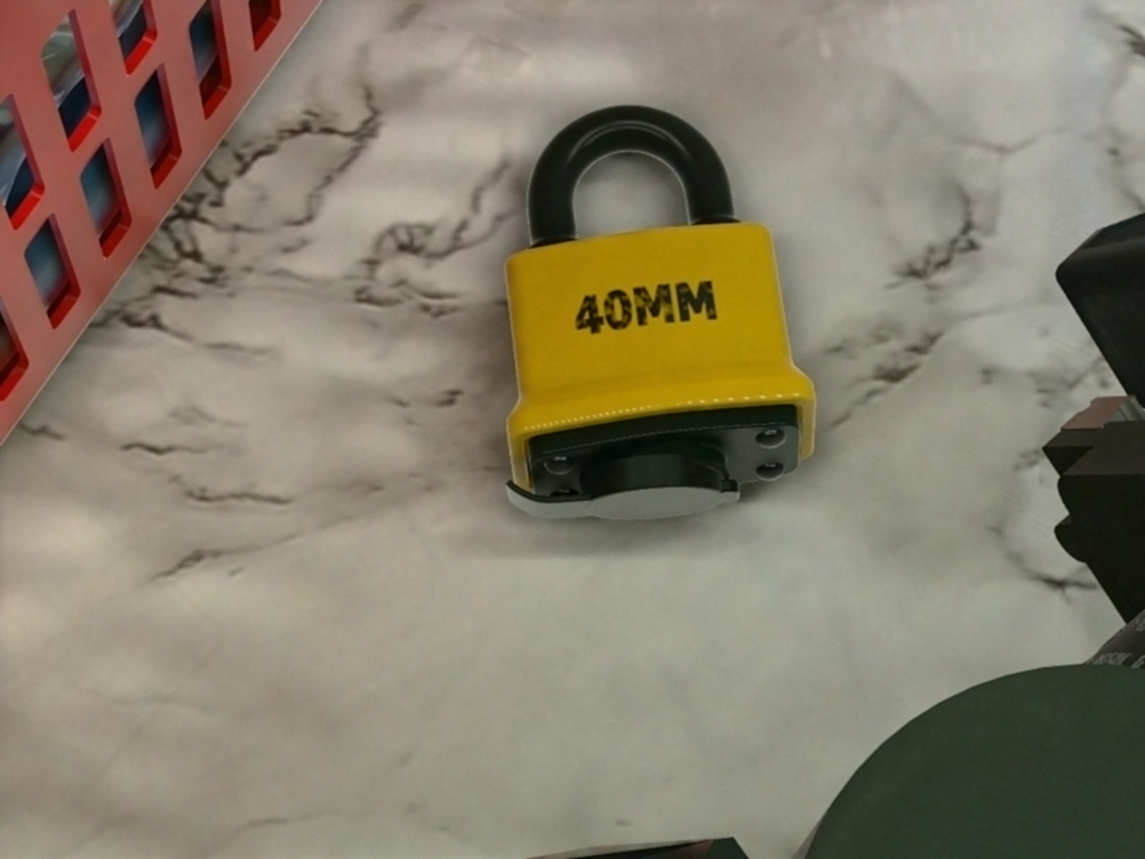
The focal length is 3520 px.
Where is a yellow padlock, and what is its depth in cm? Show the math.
Pixel: (634, 394)
Edges: (659, 108), (661, 517)
Span in pixels = √((661 − 659)² + (517 − 108)²) = 409 px
Actual span ≈ 7.0 cm
Depth = focal length × actual span / span in pixels = 3520 × 7.0 / 409 = 60.2 cm
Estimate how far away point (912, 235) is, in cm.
59.1
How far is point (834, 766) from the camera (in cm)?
56.3
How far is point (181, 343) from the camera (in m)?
0.590
